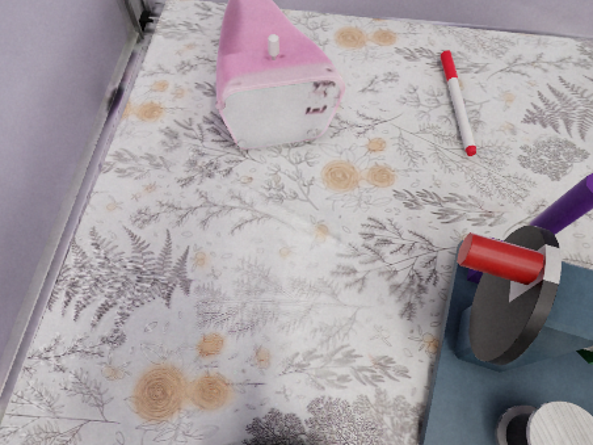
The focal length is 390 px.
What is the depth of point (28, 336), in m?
0.349
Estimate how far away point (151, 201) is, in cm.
38.6
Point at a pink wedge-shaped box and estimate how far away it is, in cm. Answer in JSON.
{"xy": [263, 51], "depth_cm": 35.5}
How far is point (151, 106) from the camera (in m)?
0.431
